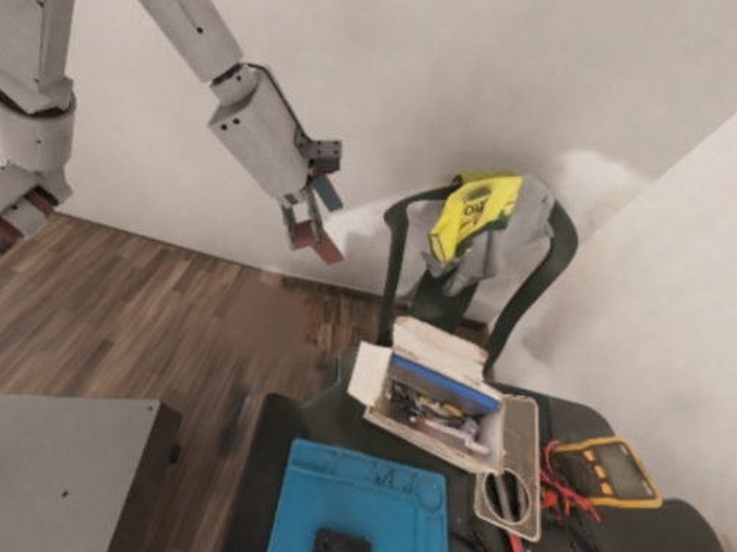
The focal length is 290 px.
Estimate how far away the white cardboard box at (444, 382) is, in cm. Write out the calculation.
Physical span ~ 20.3 cm
Edges: (414, 444), (466, 340)
Span in pixels = sqrt((466 - 414)**2 + (444 - 340)**2) = 116 px
Depth = focal length * physical span / span in pixels = 290 * 20.3 / 116 = 50.8 cm
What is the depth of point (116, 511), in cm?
62.1
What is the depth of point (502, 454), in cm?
40.4
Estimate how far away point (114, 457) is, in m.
0.677
